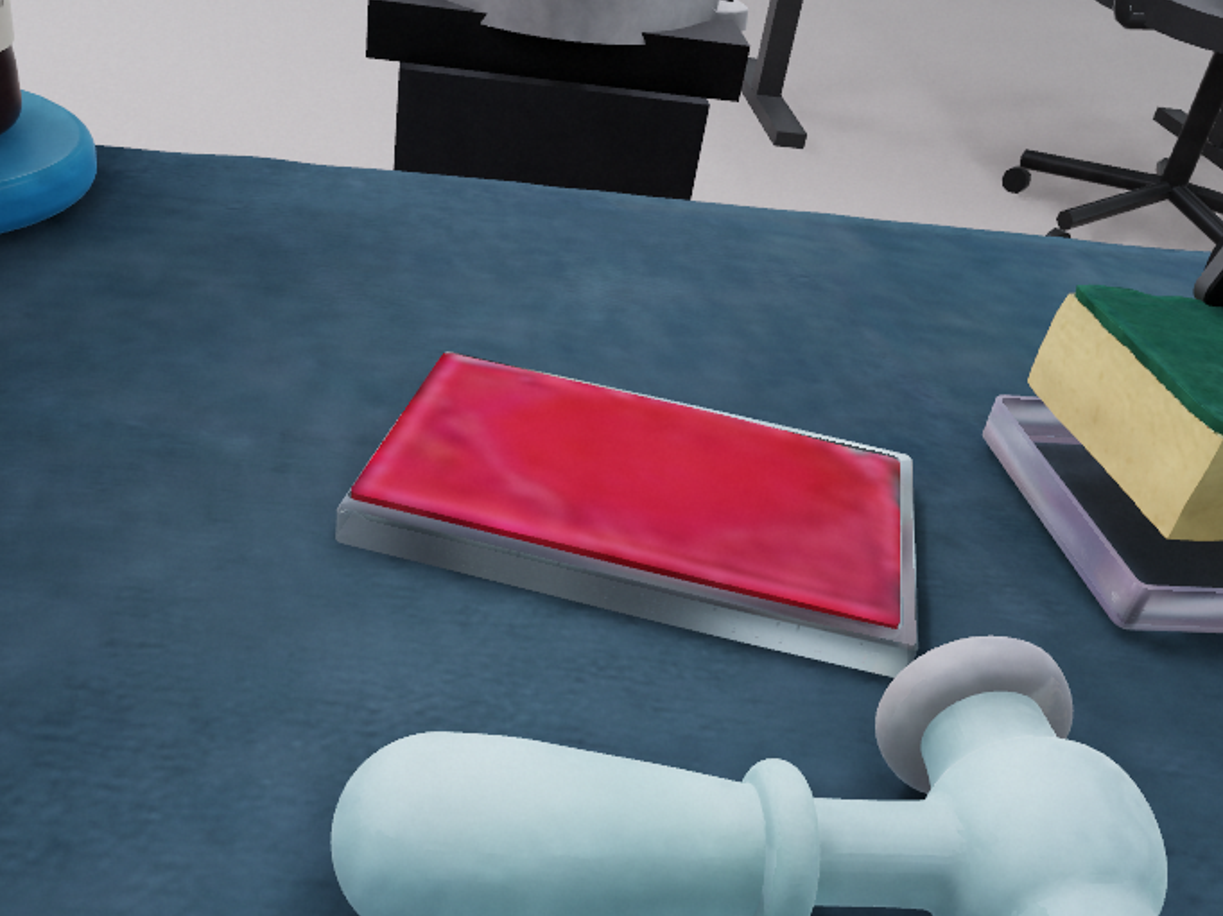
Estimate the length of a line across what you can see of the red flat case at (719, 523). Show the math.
Physical size ≈ 12.0 cm
Edge pixels: (380, 444), (916, 569)
Size in the image = sqrt((916 - 380)^2 + (569 - 444)^2) = 550 px
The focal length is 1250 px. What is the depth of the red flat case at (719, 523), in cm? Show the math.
Distance from the camera = focal length * physical size / size in the image = 1250 * 12.0 / 550 = 27.3 cm
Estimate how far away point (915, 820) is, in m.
0.19
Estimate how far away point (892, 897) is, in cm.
18.6
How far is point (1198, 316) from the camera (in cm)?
30.2
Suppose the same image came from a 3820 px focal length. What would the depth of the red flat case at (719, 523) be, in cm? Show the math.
Distance from the camera = focal length * physical size / size in the image = 3820 * 12.0 / 550 = 83.3 cm
